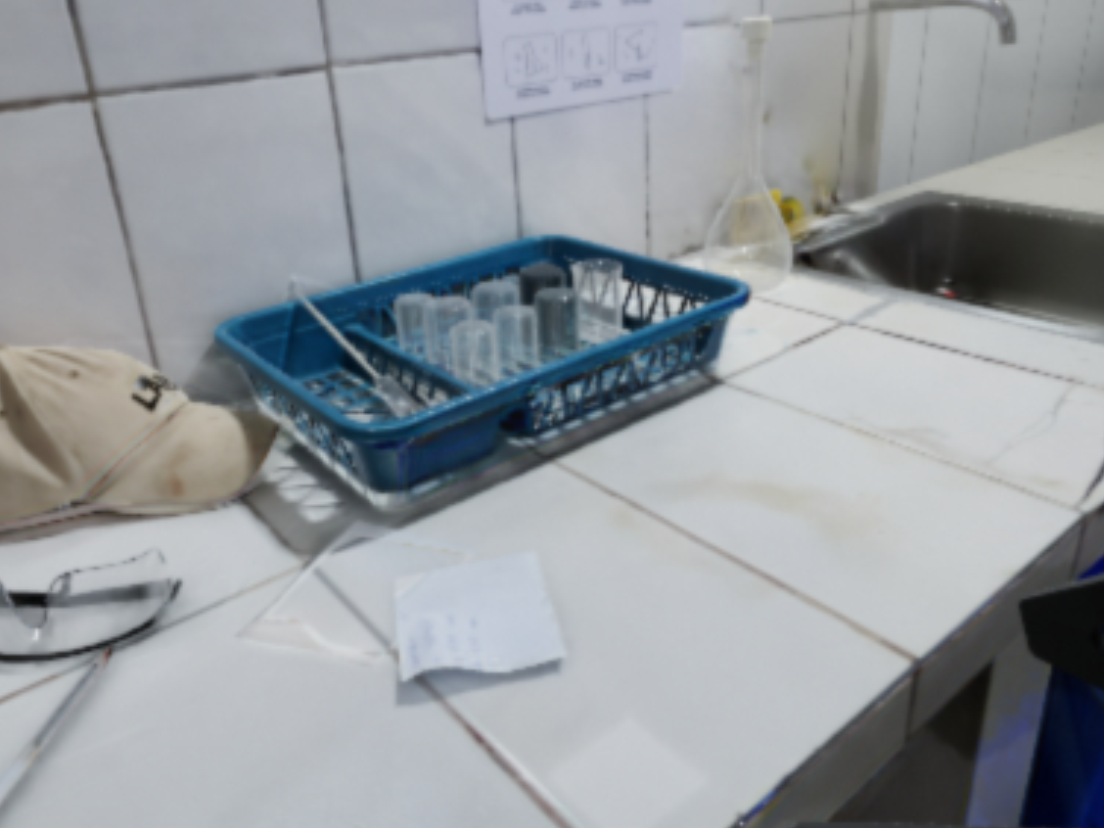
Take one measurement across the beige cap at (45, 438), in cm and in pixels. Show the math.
Physical size ≈ 12.2 cm
Edge pixels: (31, 346), (57, 510)
Apparent size = √((57 − 31)² + (510 − 346)²) = 166 px
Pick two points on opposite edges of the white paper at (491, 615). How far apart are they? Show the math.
Physical size ≈ 9.0 cm
Edge pixels: (396, 635), (551, 604)
Apparent size = √((551 − 396)² + (635 − 604)²) = 158 px
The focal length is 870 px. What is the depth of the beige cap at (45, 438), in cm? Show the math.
Depth = focal length × physical size ÷ apparent size = 870 × 12.2 ÷ 166 = 63.9 cm
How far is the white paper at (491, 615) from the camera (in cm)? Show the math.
Depth = focal length × physical size ÷ apparent size = 870 × 9.0 ÷ 158 = 49.6 cm
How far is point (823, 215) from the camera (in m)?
1.300
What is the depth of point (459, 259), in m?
0.917
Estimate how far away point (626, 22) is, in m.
0.985
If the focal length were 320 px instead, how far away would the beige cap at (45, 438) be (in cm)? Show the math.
Depth = focal length × physical size ÷ apparent size = 320 × 12.2 ÷ 166 = 23.5 cm
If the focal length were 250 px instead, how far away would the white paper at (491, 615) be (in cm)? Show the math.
Depth = focal length × physical size ÷ apparent size = 250 × 9.0 ÷ 158 = 14.2 cm
